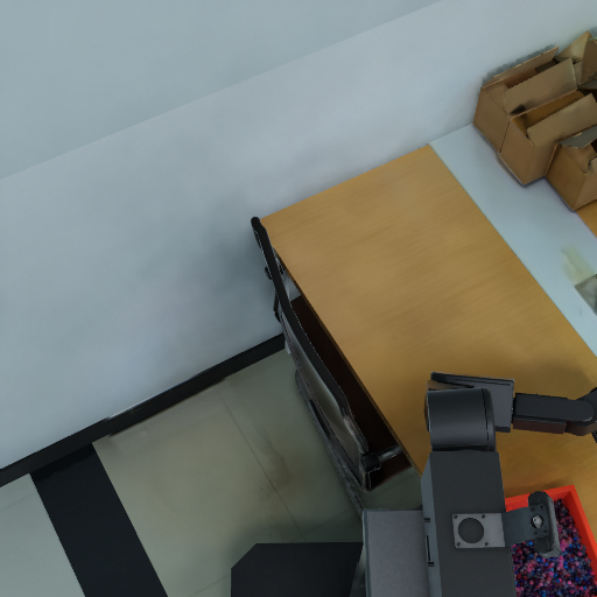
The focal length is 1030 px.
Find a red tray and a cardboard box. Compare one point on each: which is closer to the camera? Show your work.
Red tray: at (574, 515), depth ≈ 211.0 cm
Cardboard box: at (507, 91), depth ≈ 248.1 cm
Compare the depths: 211.0 < 248.1
Closer: red tray
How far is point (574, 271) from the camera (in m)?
2.452
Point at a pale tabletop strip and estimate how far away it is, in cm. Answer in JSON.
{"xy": [559, 273], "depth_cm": 244.8}
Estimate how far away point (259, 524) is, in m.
2.876
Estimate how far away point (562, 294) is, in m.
2.419
